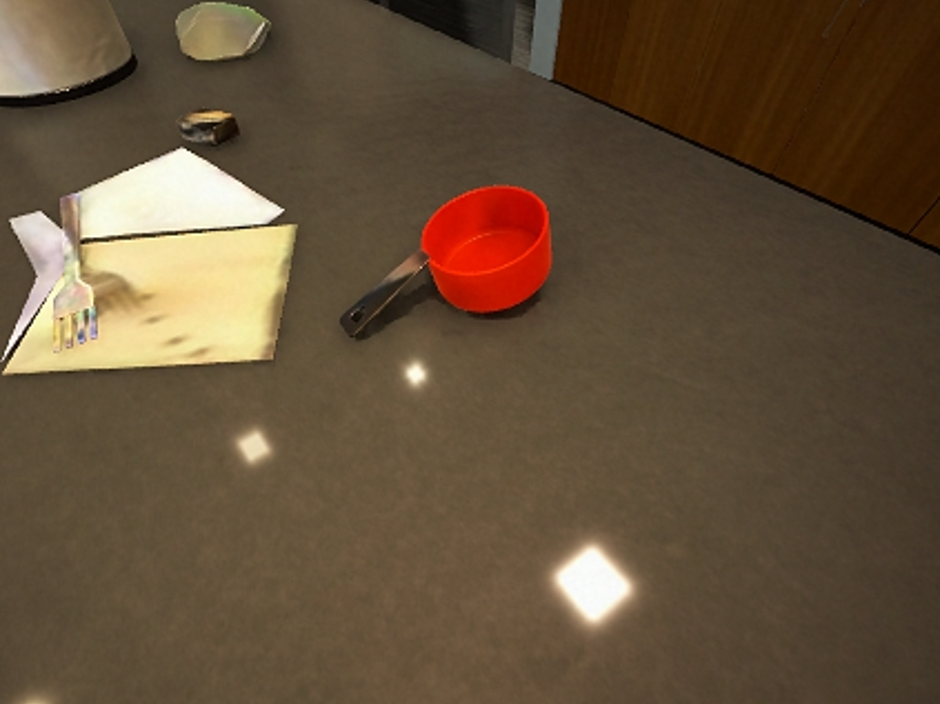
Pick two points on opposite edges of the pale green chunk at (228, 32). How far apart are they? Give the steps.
Physical size ≈ 11.4 cm
Edges: (176, 32), (266, 32)
Size in the image = 266 − 176 = 90 px
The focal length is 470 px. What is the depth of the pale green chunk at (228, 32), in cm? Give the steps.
Depth = focal length × physical size / size in the image = 470 × 11.4 / 90 = 59.5 cm
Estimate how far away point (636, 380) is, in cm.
24.3
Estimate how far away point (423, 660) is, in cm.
17.0
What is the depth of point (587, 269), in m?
0.30
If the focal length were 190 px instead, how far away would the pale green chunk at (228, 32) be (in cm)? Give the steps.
Depth = focal length × physical size / size in the image = 190 × 11.4 / 90 = 24.1 cm
